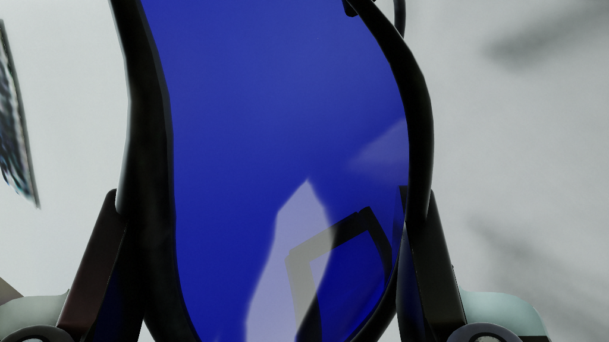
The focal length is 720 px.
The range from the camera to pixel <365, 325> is 0.149 m.
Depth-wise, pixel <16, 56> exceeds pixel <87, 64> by 0.048 m.
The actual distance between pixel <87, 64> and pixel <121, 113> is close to 0.027 m.
